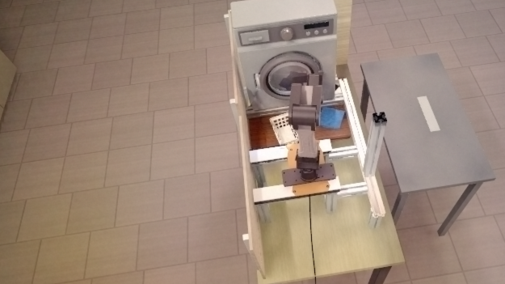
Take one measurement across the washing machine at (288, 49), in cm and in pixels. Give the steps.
True size ≈ 37.2 cm
Opposite edges: (239, 56), (336, 44)
Size in pixels = √((336 - 239)² + (56 - 44)²) = 98 px
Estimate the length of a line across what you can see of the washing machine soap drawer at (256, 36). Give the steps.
True size ≈ 9.9 cm
Opposite edges: (241, 39), (268, 35)
Size in pixels = √((268 - 241)² + (39 - 35)²) = 27 px
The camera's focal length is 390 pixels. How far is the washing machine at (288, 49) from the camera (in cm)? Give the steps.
Depth = focal length · true size / size in pixels = 390 · 37.2 / 98 = 148.0 cm
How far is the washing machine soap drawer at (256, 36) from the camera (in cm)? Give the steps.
Depth = focal length · true size / size in pixels = 390 · 9.9 / 27 = 143.0 cm
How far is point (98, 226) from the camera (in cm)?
247.1
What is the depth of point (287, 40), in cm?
142.9
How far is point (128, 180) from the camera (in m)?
2.641
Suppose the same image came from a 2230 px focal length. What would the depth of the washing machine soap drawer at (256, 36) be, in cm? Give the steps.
Depth = focal length · true size / size in pixels = 2230 · 9.9 / 27 = 817.7 cm
